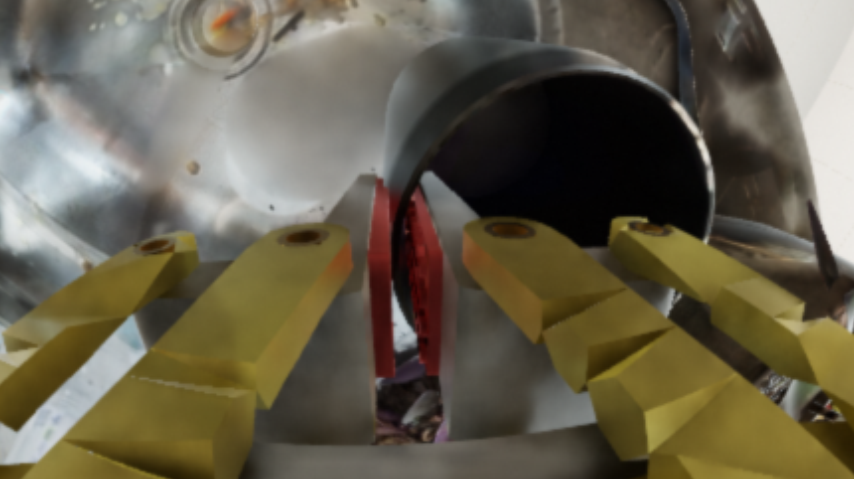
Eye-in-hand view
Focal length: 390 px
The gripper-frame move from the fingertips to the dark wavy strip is 18 cm right, 10 cm up and 11 cm forward.
